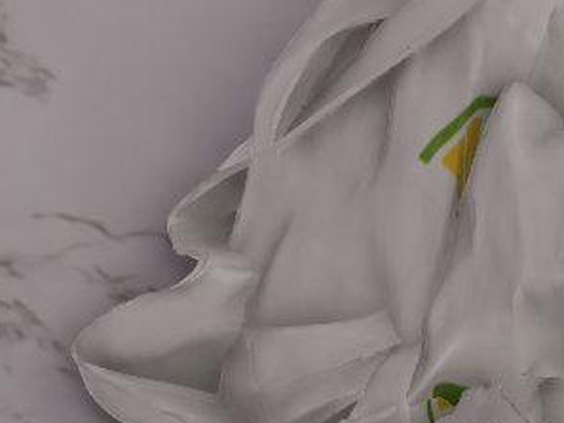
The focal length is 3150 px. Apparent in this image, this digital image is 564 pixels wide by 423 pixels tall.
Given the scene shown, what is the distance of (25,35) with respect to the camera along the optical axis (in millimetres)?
1061

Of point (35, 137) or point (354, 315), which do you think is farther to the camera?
point (35, 137)

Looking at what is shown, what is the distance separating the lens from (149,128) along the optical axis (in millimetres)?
1042

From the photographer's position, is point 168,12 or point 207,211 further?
point 168,12

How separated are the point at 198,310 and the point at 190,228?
4.3 cm

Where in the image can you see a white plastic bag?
[420, 319]

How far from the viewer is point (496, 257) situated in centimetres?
87.4

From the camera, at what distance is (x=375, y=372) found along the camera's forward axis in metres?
0.892

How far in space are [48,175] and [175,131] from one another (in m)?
0.045

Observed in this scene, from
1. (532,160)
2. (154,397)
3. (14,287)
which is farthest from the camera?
(14,287)

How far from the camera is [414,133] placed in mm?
906

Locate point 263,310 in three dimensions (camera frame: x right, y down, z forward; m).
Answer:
(-0.006, 0.029, 0.935)

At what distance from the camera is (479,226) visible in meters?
0.879

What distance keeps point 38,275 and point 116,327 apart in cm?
7.1

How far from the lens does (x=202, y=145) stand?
1039 mm

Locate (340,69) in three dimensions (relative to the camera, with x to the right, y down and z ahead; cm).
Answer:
(1.7, -4.2, 93.6)

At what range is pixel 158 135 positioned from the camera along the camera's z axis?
3.414ft

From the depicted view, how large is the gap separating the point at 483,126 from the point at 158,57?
18.3cm
